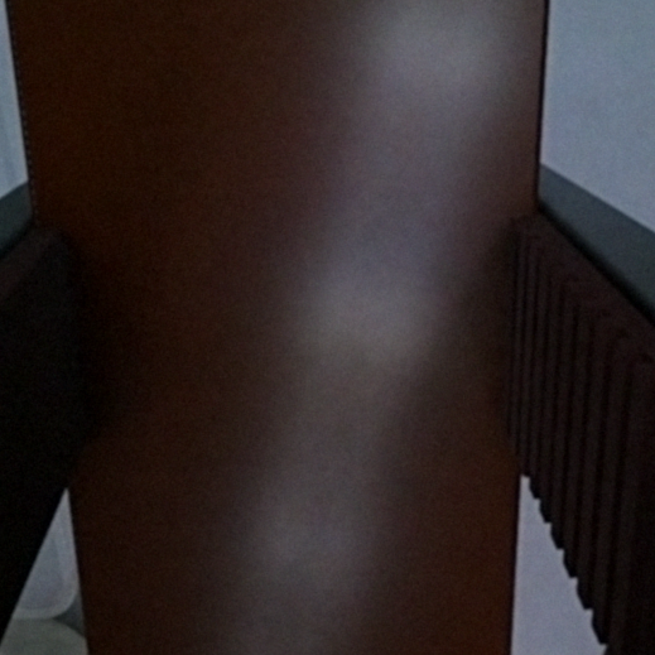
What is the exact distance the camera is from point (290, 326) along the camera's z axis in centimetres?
10.0

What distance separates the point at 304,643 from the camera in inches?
4.41

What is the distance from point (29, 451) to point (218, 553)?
1.30 inches

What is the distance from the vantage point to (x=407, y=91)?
9.3 centimetres

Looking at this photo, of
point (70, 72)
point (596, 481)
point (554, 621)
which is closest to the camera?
point (596, 481)

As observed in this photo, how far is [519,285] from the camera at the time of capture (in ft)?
0.31

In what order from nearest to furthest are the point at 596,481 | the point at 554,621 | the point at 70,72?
the point at 596,481, the point at 70,72, the point at 554,621

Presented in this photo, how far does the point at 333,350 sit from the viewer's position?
3.97 inches

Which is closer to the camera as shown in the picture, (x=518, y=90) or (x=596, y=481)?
(x=596, y=481)

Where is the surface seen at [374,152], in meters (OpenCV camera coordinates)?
(0.004, -0.016, 0.095)

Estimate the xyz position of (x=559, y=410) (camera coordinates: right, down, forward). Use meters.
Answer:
(0.018, 0.006, 0.079)

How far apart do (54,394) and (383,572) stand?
0.04m

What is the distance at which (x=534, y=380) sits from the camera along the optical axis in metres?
0.09

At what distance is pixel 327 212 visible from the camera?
9.6 cm

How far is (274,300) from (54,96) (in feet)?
0.09

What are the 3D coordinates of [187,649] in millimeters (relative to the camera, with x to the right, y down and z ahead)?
(-15, 35, 112)

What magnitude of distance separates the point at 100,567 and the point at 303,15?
59 mm

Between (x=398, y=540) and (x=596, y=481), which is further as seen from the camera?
(x=398, y=540)

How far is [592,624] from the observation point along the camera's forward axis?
0.235 ft

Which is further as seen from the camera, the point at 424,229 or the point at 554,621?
the point at 554,621

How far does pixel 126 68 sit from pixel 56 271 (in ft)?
0.06

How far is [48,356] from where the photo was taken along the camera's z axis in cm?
8.8
